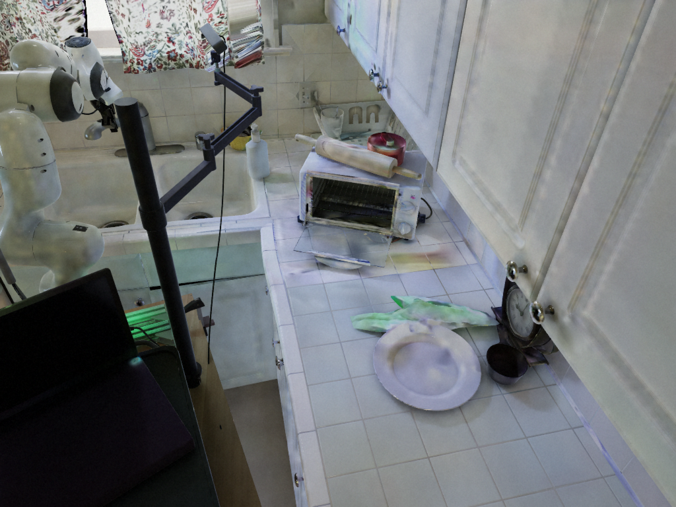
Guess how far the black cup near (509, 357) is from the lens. about 1.2 m
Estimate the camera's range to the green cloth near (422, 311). about 1.3 m
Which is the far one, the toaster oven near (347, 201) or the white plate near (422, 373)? the toaster oven
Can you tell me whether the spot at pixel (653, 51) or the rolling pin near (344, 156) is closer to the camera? the spot at pixel (653, 51)
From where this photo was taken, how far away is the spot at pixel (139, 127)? about 0.9 m
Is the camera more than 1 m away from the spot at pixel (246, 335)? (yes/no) yes
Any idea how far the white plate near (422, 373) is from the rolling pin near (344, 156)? about 0.7 m
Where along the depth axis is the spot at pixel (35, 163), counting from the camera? about 1.0 m
